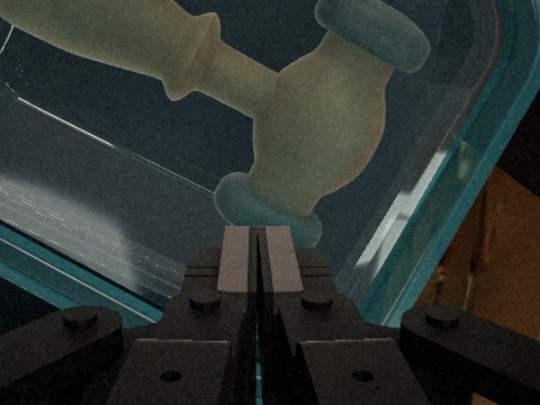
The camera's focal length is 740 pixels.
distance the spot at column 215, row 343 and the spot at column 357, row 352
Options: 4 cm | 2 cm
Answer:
2 cm
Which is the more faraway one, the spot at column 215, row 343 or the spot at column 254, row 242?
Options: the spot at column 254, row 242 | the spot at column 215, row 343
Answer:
the spot at column 254, row 242
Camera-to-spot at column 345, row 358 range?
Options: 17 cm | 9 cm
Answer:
9 cm
